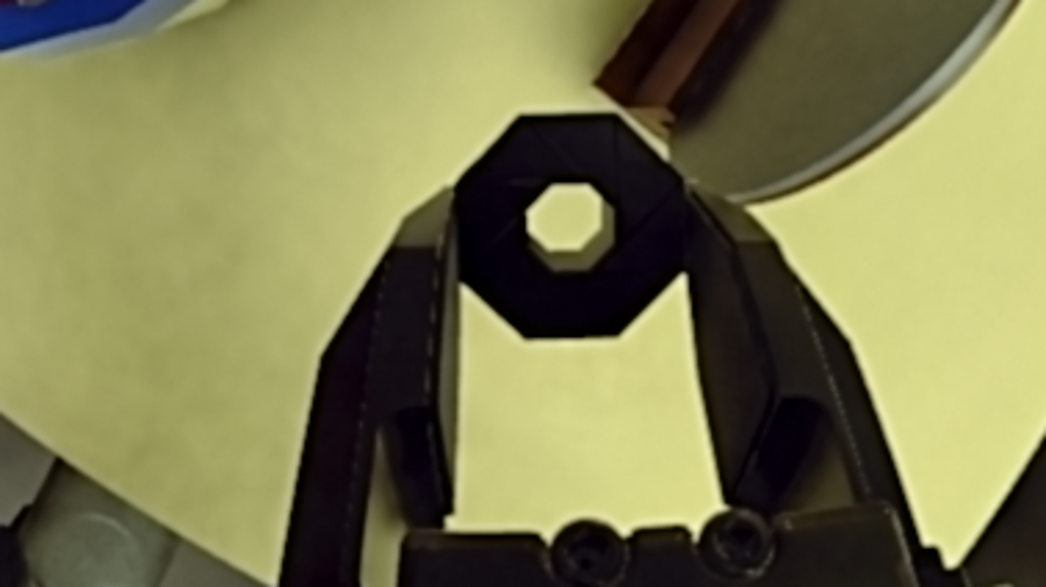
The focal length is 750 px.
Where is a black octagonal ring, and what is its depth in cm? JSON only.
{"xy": [510, 170], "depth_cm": 10.8}
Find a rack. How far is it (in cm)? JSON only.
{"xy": [682, 12], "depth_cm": 25.5}
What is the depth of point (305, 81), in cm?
24.1
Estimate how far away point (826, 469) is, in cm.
7.1
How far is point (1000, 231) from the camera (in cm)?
30.0
